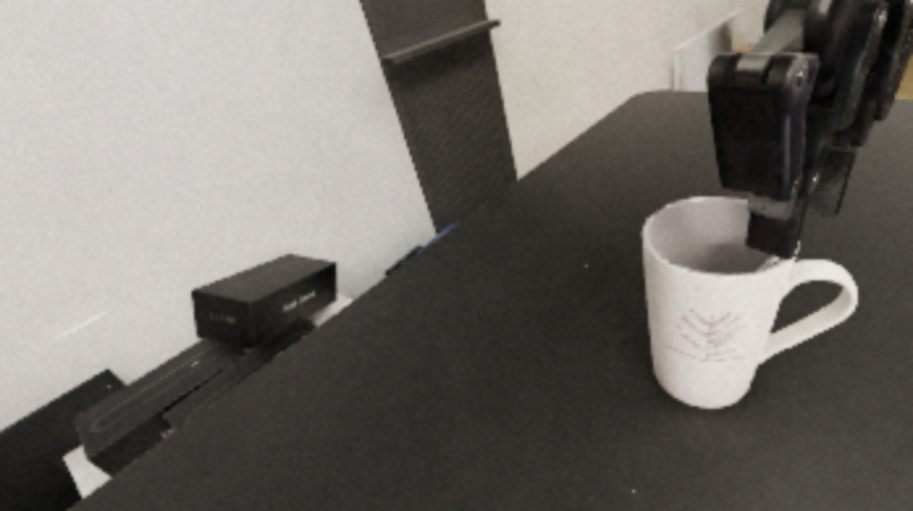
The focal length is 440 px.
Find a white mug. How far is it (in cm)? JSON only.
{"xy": [691, 250], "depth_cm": 31.4}
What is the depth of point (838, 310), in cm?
26.5
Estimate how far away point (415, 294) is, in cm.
46.7
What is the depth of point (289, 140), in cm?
77.4
